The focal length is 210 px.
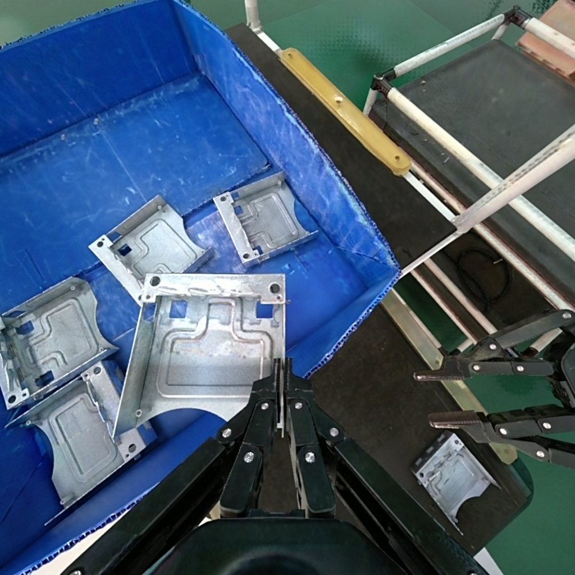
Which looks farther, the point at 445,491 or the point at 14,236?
the point at 445,491

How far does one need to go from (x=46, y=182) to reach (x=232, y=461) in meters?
0.46

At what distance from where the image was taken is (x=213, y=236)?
31.5 cm

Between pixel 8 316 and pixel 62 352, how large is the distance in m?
0.08

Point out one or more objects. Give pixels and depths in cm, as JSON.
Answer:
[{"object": "silver metal accessory", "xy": [211, 349], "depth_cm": 17.4}, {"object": "black flexible cord", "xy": [504, 263], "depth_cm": 95.6}]

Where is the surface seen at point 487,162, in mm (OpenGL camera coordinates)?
(621, 388, -665)

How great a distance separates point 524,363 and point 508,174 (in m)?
0.80

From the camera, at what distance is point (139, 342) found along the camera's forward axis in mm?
159

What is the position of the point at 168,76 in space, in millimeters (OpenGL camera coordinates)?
(-197, 349, -355)

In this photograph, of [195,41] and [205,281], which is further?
[195,41]

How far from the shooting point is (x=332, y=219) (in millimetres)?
290

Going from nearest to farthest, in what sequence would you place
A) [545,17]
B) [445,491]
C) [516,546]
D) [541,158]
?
[541,158] < [445,491] < [545,17] < [516,546]

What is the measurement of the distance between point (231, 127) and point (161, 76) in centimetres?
14.1

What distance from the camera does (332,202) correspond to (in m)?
0.27

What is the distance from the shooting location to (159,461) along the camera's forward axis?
0.21 m

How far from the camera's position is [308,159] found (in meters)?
0.27

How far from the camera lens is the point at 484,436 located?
0.571 feet

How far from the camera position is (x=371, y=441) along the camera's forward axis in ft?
1.42
